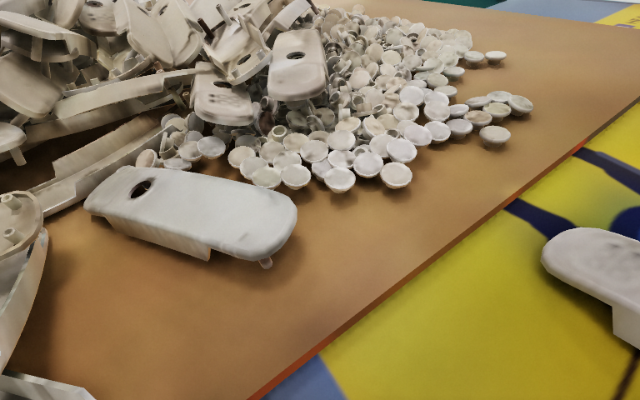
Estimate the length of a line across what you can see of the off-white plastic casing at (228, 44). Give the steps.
Physical span ≈ 2.8 cm
Opposite edges: (209, 59), (254, 26)
Apparent span = √((254 − 209)² + (59 − 26)²) = 56 px
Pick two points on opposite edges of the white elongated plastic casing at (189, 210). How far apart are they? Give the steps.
Physical span ≈ 2.7 cm
Opposite edges: (180, 252), (199, 173)
Apparent span = √((199 − 180)² + (252 − 173)²) = 81 px
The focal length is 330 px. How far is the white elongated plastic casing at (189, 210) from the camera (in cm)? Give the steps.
Distance from the camera = focal length × physical span ÷ apparent span = 330 × 2.7 ÷ 81 = 11.0 cm
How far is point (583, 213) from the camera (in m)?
0.111
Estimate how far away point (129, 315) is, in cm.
9.7
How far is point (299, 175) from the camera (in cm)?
12.1
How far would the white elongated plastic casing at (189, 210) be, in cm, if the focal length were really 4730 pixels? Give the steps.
Distance from the camera = focal length × physical span ÷ apparent span = 4730 × 2.7 ÷ 81 = 157.7 cm
